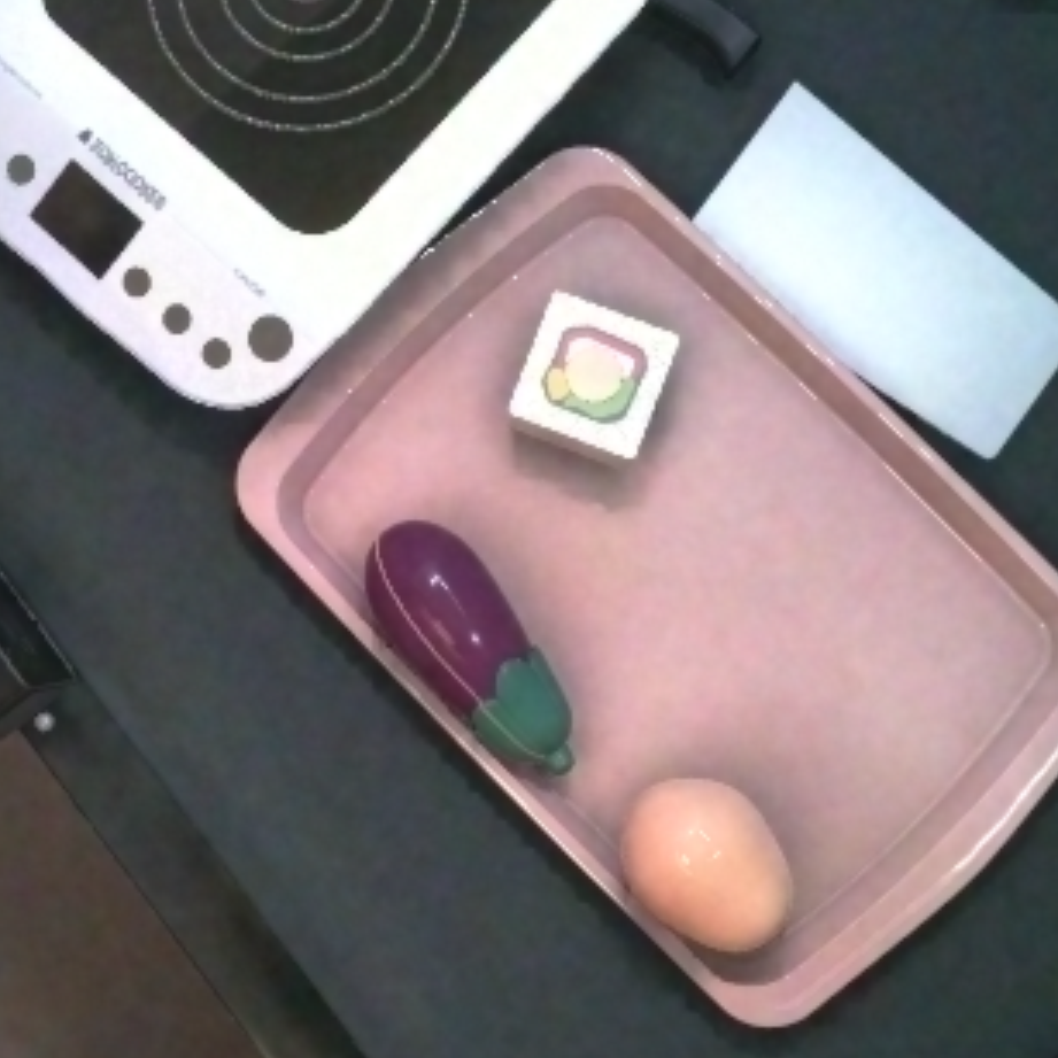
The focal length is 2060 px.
The bigger of the two, the purple eggplant or the flat white slab, is the flat white slab.
The egg at [708, 828] is roughly 0.039 metres across.
Side to side, the width of the purple eggplant is about 0.030 metres.
